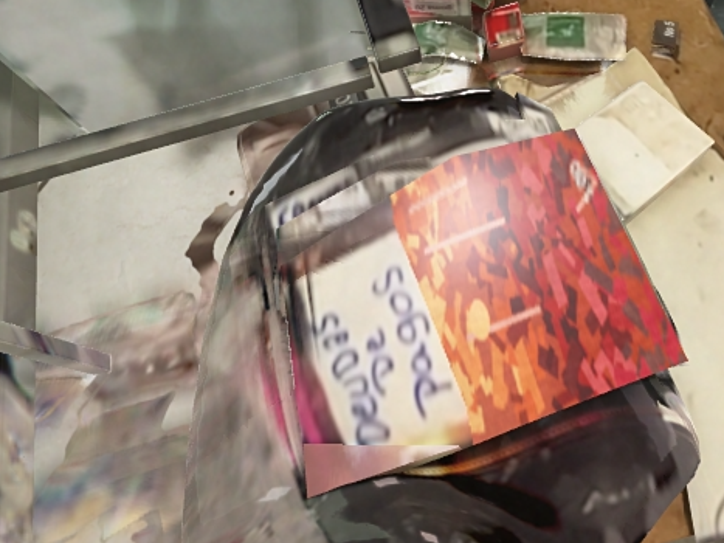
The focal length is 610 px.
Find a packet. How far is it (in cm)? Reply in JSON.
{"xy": [582, 34], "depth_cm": 56.3}
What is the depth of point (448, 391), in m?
0.370
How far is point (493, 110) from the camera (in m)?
0.425
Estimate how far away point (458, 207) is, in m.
0.387
